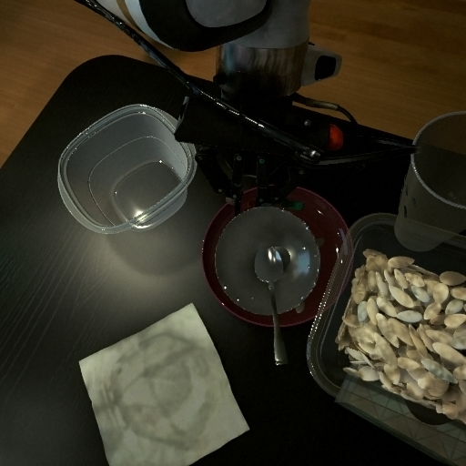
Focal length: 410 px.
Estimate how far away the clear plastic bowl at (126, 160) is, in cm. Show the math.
True span ≈ 15.6 cm
Edge pixels: (93, 123), (161, 221)
Apparent span = sqrt((161 - 93)^2 + (221 - 123)^2) = 119 px
Depth = focal length * true span / apparent span = 410 * 15.6 / 119 = 53.7 cm
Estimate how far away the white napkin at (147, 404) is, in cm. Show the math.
True span ≈ 16.0 cm
Edge pixels: (99, 429), (222, 367)
Apparent span = sqrt((222 - 99)^2 + (429 - 367)^2) = 138 px
Depth = focal length * true span / apparent span = 410 * 16.0 / 138 = 47.5 cm
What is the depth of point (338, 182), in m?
0.560
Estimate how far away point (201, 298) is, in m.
0.526
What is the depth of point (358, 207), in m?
0.542
